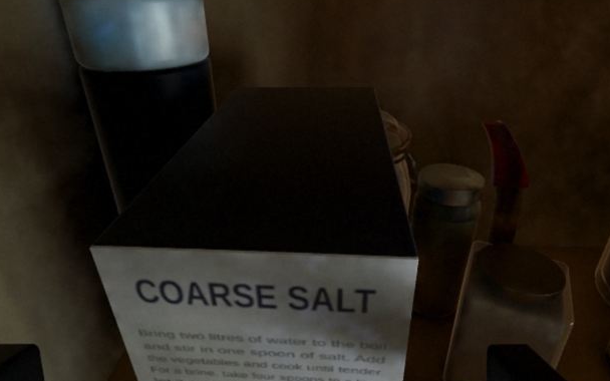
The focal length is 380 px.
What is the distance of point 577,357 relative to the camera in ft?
0.802

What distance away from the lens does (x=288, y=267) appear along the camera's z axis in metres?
0.080

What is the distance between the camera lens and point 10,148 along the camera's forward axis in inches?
6.29

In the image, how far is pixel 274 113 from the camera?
159 millimetres

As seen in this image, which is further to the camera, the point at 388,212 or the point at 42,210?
the point at 42,210

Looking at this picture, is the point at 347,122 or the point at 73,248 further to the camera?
the point at 73,248

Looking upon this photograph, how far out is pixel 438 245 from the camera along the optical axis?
24.5 cm

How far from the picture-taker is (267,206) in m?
0.095

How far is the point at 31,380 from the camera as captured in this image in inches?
2.82

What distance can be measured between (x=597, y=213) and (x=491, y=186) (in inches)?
3.87

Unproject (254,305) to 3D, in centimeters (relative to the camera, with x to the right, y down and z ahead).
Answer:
(-1.1, 2.6, 8.6)

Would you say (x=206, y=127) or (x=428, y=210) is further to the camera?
(x=428, y=210)

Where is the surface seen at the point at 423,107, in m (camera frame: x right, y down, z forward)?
(0.092, -0.064, 0.295)

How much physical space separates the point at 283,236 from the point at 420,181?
17.8 cm

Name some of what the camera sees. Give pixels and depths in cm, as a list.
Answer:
- salt box (294,247): 8.0 cm

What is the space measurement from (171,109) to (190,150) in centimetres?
7.3

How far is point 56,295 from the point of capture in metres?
0.190
